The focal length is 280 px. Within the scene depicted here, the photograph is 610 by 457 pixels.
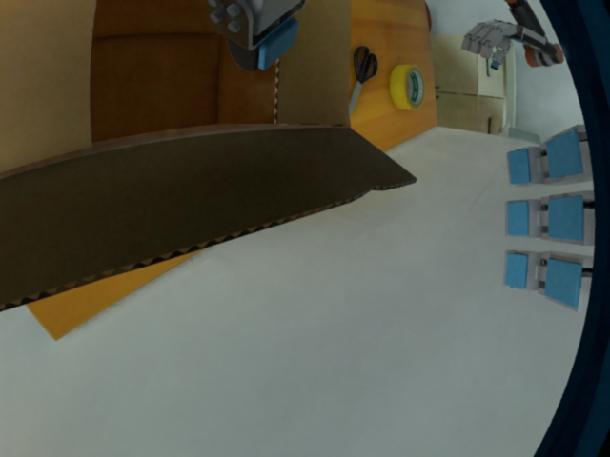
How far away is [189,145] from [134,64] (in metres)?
0.24

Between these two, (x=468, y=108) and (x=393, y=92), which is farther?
(x=468, y=108)

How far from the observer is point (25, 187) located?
69mm

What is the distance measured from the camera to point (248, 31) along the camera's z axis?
7.4 centimetres

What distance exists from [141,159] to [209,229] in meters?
0.05

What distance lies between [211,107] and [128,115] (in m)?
0.11

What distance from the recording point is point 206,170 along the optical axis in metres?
0.11

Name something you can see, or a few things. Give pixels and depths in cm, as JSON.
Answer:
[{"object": "black handled scissors", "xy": [362, 75], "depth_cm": 47.6}]

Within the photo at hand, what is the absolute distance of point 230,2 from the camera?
0.207 ft

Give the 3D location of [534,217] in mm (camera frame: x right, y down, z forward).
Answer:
(144, -7, 138)

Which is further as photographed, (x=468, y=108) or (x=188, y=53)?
(x=468, y=108)

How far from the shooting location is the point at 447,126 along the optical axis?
1516mm

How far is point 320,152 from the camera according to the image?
14.7cm

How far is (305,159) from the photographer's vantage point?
13.7 cm

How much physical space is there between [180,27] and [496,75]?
5.194 feet

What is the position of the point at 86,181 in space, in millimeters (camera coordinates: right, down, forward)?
(-81, -17, 82)

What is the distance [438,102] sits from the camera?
1.48 m
